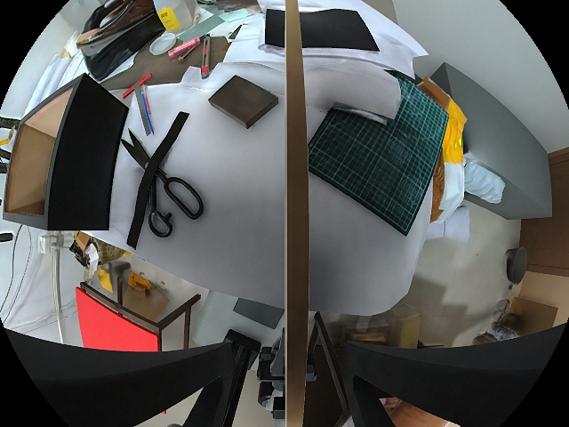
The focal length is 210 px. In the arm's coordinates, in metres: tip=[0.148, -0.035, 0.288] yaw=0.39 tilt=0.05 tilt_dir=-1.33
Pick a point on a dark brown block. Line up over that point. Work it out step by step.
Dark brown block: pixel (230, 96)
Spot straight below the gripper: (286, 259)
Gap right in the image ≈ -0.093 m
Gap up in the image ≈ 0.260 m
Image right, in the arm's axes = (cos(yaw), sin(yaw)) = (cos(0.39), sin(0.39)) = (0.925, 0.380)
Image up, in the arm's axes = (-sin(yaw), cos(yaw)) = (-0.380, 0.925)
Move = gap right * image right + gap up * image up = -0.093 * (0.925, 0.380) + 0.260 * (-0.380, 0.925) = (-0.185, 0.205) m
Goal = tip + move = (0.148, -0.035) + (-0.185, 0.205) = (-0.037, 0.170) m
Length of the move = sqrt((-0.185)^2 + 0.205^2) = 0.276 m
Lined up before moving (within 0.02 m)? 0.276 >= 0.02, so no
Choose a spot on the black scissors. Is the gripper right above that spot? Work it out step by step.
Black scissors: pixel (168, 181)
Spot straight below the gripper: (286, 259)
Gap right in the image ≈ -0.196 m
Gap up in the image ≈ 0.121 m
Image right, in the arm's axes = (cos(yaw), sin(yaw)) = (cos(0.39), sin(0.39)) = (0.925, 0.380)
Image up, in the arm's axes = (-sin(yaw), cos(yaw)) = (-0.380, 0.925)
Move = gap right * image right + gap up * image up = -0.196 * (0.925, 0.380) + 0.121 * (-0.380, 0.925) = (-0.227, 0.037) m
Goal = tip + move = (0.148, -0.035) + (-0.227, 0.037) = (-0.079, 0.002) m
Length of the move = sqrt((-0.227)^2 + 0.037^2) = 0.230 m
Lined up (within 0.02 m)? 0.230 >= 0.02, so no
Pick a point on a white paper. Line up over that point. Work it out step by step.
White paper: pixel (363, 87)
Spot straight below the gripper: (286, 259)
Gap right in the image ≈ 0.122 m
Gap up in the image ≈ 0.267 m
Image right, in the arm's axes = (cos(yaw), sin(yaw)) = (cos(0.39), sin(0.39)) = (0.925, 0.380)
Image up, in the arm's axes = (-sin(yaw), cos(yaw)) = (-0.380, 0.925)
Move = gap right * image right + gap up * image up = 0.122 * (0.925, 0.380) + 0.267 * (-0.380, 0.925) = (0.011, 0.293) m
Goal = tip + move = (0.148, -0.035) + (0.011, 0.293) = (0.159, 0.258) m
Length of the move = sqrt(0.011^2 + 0.293^2) = 0.293 m
Lined up before moving (within 0.02 m)? 0.293 >= 0.02, so no
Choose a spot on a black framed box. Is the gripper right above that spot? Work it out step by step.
Black framed box: pixel (85, 143)
Spot straight below the gripper: (286, 259)
Gap right in the image ≈ -0.344 m
Gap up in the image ≈ 0.181 m
Image right, in the arm's axes = (cos(yaw), sin(yaw)) = (cos(0.39), sin(0.39)) = (0.925, 0.380)
Image up, in the arm's axes = (-sin(yaw), cos(yaw)) = (-0.380, 0.925)
Move = gap right * image right + gap up * image up = -0.344 * (0.925, 0.380) + 0.181 * (-0.380, 0.925) = (-0.387, 0.037) m
Goal = tip + move = (0.148, -0.035) + (-0.387, 0.037) = (-0.239, 0.002) m
Length of the move = sqrt((-0.387)^2 + 0.037^2) = 0.389 m
Lined up (within 0.02 m)? 0.389 >= 0.02, so no
